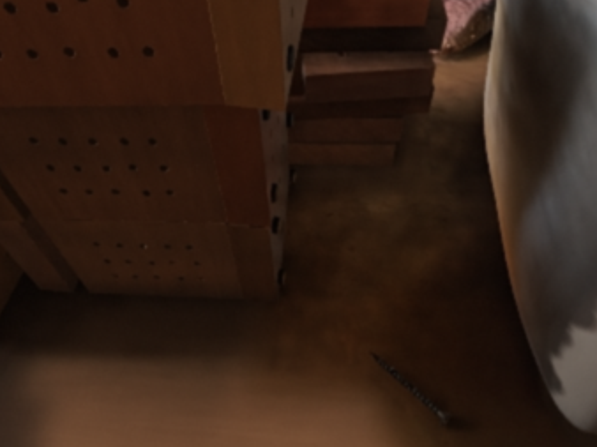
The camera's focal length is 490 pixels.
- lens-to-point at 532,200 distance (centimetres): 18.0
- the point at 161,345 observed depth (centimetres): 24.7
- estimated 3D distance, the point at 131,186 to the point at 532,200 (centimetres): 14.7
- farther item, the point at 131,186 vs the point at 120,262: point at 120,262
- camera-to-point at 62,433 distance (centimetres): 22.4
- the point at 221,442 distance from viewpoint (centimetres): 22.2
